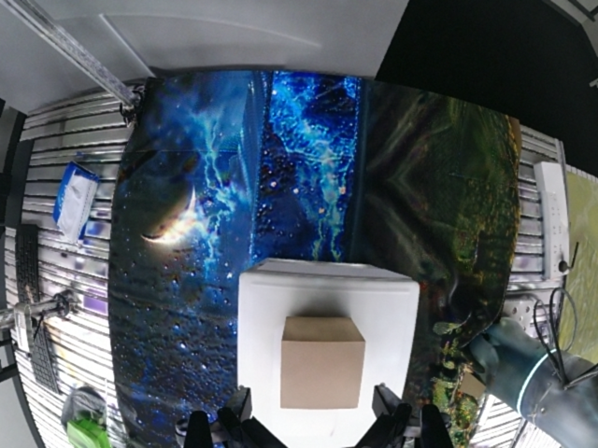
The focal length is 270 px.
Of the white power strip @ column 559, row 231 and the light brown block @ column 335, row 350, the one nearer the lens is the light brown block.
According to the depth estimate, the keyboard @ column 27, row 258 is 416 mm from the camera.
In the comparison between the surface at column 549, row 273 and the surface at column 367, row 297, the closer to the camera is the surface at column 367, row 297.
